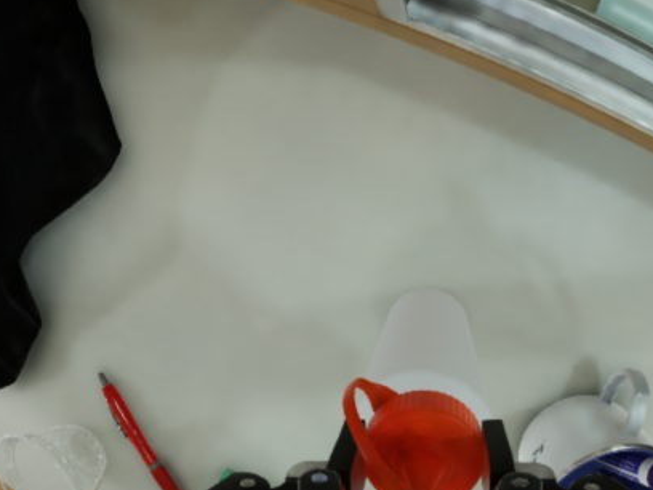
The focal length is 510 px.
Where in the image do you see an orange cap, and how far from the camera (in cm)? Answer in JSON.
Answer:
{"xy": [445, 457], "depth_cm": 15.1}

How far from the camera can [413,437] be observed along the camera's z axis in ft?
0.507

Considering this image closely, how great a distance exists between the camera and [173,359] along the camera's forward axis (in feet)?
1.202

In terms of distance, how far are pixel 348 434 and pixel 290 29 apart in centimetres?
26.2

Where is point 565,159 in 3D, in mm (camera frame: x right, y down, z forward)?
(150, -54, 291)

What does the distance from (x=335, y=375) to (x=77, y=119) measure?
25.5 cm

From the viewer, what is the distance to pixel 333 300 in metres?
0.334

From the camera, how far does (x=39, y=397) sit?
406mm

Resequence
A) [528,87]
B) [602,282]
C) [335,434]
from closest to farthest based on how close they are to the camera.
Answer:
[528,87], [602,282], [335,434]

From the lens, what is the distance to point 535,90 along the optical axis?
211 mm

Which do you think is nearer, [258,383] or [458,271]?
[458,271]

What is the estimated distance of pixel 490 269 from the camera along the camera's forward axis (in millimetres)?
310

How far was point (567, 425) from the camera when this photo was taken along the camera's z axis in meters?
0.271

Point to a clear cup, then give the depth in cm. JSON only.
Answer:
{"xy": [74, 479], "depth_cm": 33.0}

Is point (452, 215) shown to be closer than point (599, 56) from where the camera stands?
No

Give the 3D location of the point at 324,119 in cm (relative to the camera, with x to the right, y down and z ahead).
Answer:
(-0.3, -8.1, 32.1)

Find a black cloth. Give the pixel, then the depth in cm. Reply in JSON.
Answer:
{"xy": [0, 72], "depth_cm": 28.8}

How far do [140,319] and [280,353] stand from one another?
0.114 meters

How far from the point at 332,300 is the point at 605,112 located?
20.8 cm

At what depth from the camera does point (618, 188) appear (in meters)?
0.285
